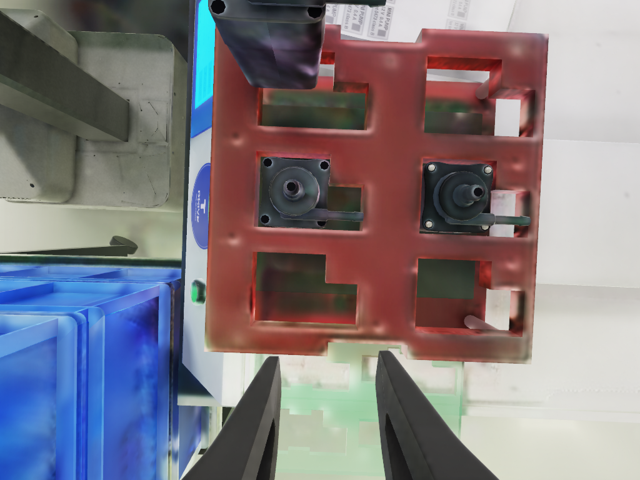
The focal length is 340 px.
Q: Tell me whether the surface at 128,475 is left or right of the end effector.
A: left
Q: In which lateral direction, left or right, does the surface at 219,127 sit relative to the gripper?
A: left
Q: Before approaching the surface at 359,162, how far must I move horizontally and vertically to be lined up in mm?
A: right by 21 mm; up by 16 mm
Q: Along the approach axis, how far is the surface at 128,475 ahead of the jaws in mm?
A: 131 mm
Q: Robot self-check: advance 95 mm in gripper direction; still short of the surface at 359,162?
A: yes
